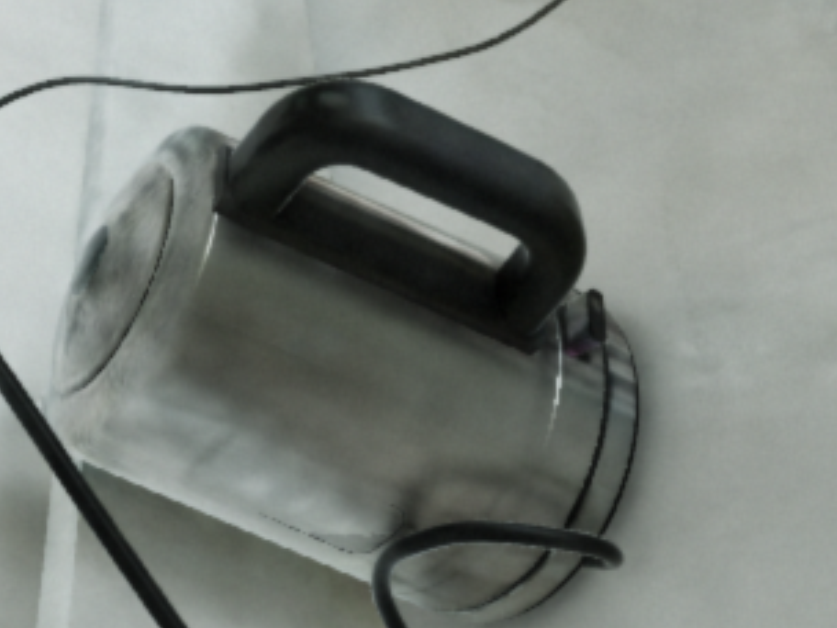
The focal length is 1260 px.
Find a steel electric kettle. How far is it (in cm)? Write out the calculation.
Location: (411, 345)
Edge pixels: (102, 217), (605, 432)
Size in pixels = √((605 − 102)² + (432 − 217)²) = 547 px
Real size ≈ 19.3 cm
Depth = focal length × real size / size in pixels = 1260 × 19.3 / 547 = 44.5 cm
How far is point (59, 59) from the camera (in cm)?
72.6
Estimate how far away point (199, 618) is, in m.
0.471
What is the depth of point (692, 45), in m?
0.534
